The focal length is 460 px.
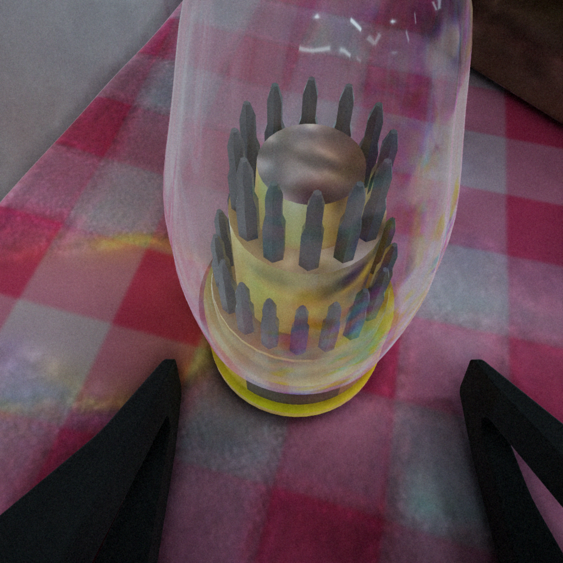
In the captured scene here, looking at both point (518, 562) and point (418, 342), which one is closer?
point (518, 562)

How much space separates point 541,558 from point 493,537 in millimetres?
12

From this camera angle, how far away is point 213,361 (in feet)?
0.463

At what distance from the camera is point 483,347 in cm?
14.5

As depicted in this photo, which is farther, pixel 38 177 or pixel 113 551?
pixel 38 177

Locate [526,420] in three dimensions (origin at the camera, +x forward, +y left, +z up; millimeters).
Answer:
(98, -52, -30)

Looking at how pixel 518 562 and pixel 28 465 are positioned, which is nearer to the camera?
pixel 518 562

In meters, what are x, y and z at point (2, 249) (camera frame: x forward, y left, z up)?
(0.153, 0.092, 0.011)

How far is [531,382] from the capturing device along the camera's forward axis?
13.9 cm

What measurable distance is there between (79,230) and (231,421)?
8.4 cm

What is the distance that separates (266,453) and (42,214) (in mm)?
111

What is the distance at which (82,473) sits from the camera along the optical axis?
8.2cm

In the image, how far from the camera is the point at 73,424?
0.130 m

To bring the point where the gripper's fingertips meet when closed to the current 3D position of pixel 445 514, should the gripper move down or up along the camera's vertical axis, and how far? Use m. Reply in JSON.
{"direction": "down", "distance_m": 0.035}

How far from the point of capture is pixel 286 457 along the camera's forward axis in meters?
0.128

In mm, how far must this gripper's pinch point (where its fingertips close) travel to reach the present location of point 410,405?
29

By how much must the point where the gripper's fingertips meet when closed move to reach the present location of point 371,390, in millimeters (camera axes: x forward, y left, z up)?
(8, -15, -6)

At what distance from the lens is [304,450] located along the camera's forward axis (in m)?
0.129

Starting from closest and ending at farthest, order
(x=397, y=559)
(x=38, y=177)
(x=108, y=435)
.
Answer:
(x=108, y=435), (x=397, y=559), (x=38, y=177)

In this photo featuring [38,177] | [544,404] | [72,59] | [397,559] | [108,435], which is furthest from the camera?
[72,59]

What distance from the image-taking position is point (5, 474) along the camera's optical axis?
0.123 meters

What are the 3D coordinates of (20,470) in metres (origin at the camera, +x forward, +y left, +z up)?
(0.124, 0.070, -0.050)

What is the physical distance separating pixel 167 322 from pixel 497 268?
113mm

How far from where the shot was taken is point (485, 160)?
0.185 metres

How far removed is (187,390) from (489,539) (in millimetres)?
89

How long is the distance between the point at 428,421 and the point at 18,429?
0.379ft

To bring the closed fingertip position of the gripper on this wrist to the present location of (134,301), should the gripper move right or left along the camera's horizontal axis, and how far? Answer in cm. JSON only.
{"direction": "left", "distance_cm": 5.8}
